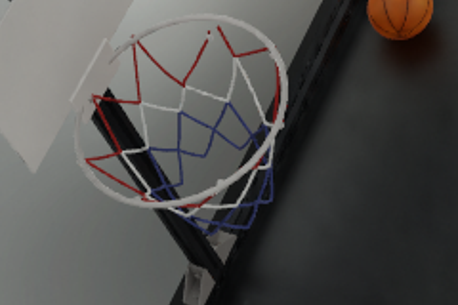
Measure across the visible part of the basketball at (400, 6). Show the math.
True size ~ 6.4 cm
Opposite edges: (368, 6), (433, 6)
Apparent size = 433 - 368 = 65 px
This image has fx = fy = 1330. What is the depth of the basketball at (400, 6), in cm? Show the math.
Distance = focal length * true size / apparent size = 1330 * 6.4 / 65 = 131.0 cm
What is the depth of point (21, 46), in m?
0.931
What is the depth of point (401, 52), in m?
1.371
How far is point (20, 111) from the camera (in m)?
0.947
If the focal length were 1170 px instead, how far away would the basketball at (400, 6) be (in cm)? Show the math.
Distance = focal length * true size / apparent size = 1170 * 6.4 / 65 = 115.2 cm
